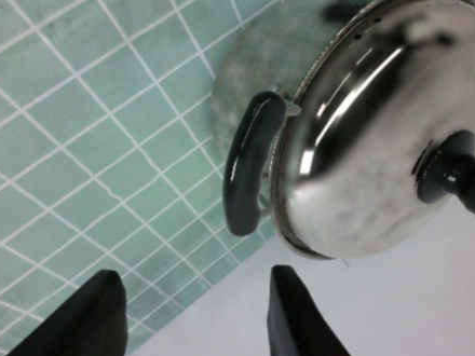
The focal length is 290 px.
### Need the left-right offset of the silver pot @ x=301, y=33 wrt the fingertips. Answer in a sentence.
Measured left/right from the fingertips, the silver pot @ x=301, y=33 sits 2.3 inches to the right.

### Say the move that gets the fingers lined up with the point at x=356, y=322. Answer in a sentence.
You point straight at the point at x=356, y=322 after moving 5.7 inches to the right and 8.4 inches down.

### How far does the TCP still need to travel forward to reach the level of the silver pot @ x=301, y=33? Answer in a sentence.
The approach depth from the fingertips to the silver pot @ x=301, y=33 is about 6.0 inches.

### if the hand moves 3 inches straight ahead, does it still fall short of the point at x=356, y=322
yes

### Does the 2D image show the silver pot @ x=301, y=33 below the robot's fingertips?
No.

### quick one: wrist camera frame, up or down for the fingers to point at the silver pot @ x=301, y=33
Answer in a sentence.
To point straight at the silver pot @ x=301, y=33, the robot's hand shifts in its camera picture up.

